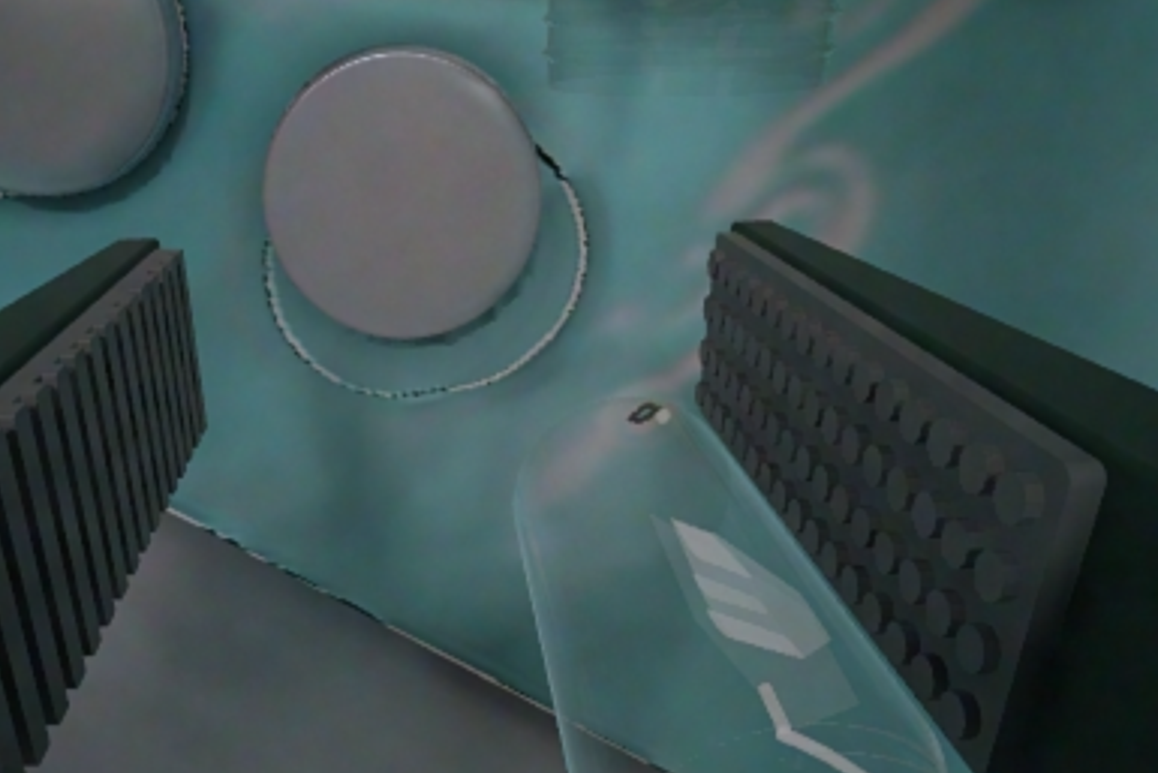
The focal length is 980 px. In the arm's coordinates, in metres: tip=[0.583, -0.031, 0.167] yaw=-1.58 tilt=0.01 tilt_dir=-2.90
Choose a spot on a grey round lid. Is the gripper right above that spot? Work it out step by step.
Grey round lid: at (428, 236)
Spot straight below the gripper: (433, 218)
Error right in the image ≈ -0.001 m
Error up in the image ≈ -0.003 m
Image right, in the arm's axes = (cos(yaw), sin(yaw)) = (cos(-1.58), sin(-1.58)) = (-0.009, -1.000)
Image up, in the arm's axes = (-sin(yaw), cos(yaw)) = (1.000, -0.009)
Move = error right × image right + error up × image up = -0.001 × (-0.009, -1.000) + (-0.003) × (1.000, -0.009) = (-0.003, 0.001) m
New position = tip + move = (0.583, -0.031) + (-0.003, 0.001) = (0.580, -0.030) m
Length of the move = √((-0.003)² + 0.001²) = 0.003 m
Lined up (within 0.02 m)? 0.003 < 0.02, so yes
